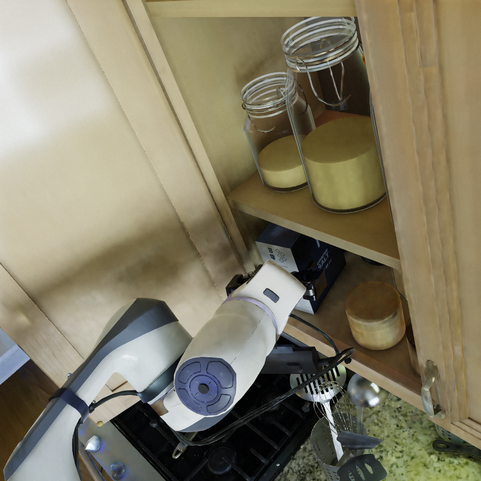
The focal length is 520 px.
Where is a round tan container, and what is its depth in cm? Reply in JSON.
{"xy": [370, 319], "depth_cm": 78.6}
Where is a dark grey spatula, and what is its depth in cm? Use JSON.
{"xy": [352, 438], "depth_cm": 100.1}
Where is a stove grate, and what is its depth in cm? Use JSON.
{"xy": [297, 423], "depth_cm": 132.6}
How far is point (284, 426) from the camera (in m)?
1.37
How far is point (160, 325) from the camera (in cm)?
62.9
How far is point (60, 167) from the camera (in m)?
0.66
